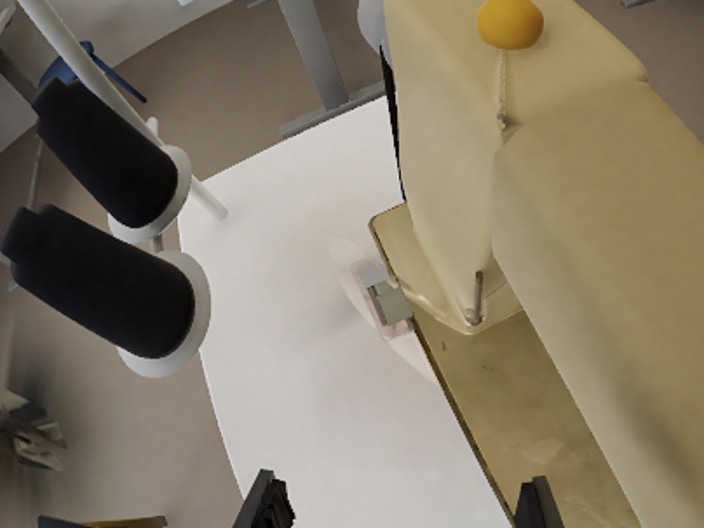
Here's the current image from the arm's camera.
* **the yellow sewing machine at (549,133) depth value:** 4.8 inches
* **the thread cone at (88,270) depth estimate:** 7.1 inches
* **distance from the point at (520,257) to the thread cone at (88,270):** 7.6 inches
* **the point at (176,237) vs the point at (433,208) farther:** the point at (176,237)
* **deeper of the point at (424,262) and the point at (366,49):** the point at (366,49)
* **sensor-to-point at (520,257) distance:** 6.0 inches
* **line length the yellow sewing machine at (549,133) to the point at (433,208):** 5.2 inches
